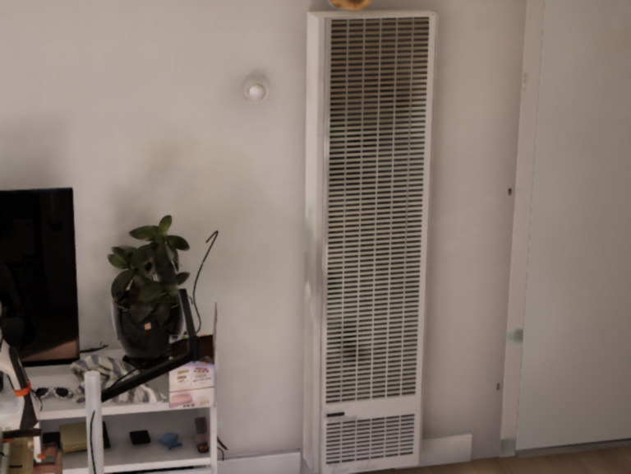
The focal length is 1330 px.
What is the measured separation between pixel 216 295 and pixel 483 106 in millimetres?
1129

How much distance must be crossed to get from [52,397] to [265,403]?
2.980ft

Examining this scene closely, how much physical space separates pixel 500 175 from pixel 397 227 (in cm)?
46.1

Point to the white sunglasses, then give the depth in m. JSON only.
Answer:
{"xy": [57, 391], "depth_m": 4.092}

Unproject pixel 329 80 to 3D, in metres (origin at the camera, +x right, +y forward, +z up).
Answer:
(0.046, 4.270, 0.503)

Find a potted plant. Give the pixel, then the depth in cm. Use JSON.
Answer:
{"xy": [138, 324], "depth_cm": 417.6}

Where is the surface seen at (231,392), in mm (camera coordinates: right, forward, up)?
(-297, 4688, -547)

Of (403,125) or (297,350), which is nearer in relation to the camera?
(403,125)

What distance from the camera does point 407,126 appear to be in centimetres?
439.2

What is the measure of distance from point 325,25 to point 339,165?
0.463 meters

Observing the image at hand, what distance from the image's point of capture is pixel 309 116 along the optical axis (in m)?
4.408

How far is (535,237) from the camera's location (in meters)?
4.787

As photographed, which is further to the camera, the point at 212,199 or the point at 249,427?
the point at 249,427

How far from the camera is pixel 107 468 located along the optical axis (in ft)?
13.443

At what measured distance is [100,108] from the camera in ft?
14.025

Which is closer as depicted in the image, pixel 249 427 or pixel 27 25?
pixel 27 25

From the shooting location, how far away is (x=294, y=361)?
4.712 meters

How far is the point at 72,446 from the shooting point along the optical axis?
4.164 meters

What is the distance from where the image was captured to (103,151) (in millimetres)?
4320
